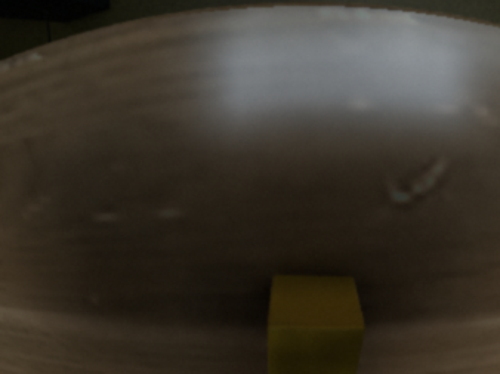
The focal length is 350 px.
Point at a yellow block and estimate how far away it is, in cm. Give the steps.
Pixel: (311, 349)
Opposite edges: (268, 331), (365, 331)
Size in the image = 365 - 268 = 97 px
Actual size ≈ 2.7 cm
Distance from the camera = focal length * actual size / size in the image = 350 * 2.7 / 97 = 9.7 cm
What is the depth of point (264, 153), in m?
0.099
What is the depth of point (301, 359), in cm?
9.8
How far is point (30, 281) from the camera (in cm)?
12.1
